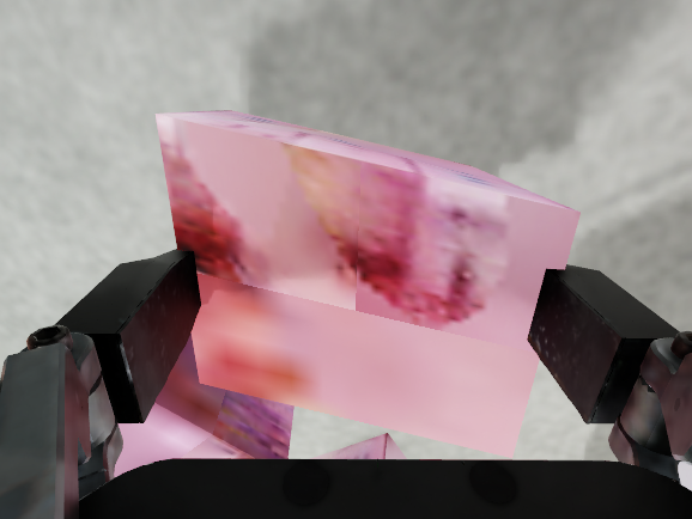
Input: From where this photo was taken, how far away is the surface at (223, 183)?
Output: Around 9.3 cm
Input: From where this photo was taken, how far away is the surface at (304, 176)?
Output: Around 9.0 cm
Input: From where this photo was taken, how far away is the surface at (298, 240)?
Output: Around 9.7 cm
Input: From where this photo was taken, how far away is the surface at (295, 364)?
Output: Around 11.2 cm
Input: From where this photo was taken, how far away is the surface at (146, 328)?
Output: Around 7.5 cm
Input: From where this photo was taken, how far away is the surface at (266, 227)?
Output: Around 9.6 cm
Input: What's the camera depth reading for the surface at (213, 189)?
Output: Around 9.4 cm
